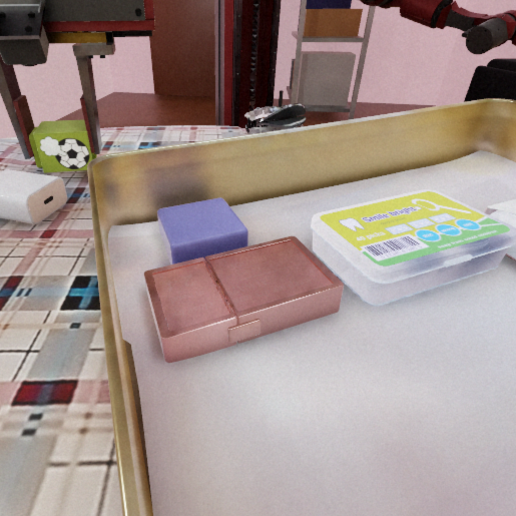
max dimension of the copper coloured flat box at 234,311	3 in
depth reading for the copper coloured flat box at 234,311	5 in
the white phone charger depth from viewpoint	9 in
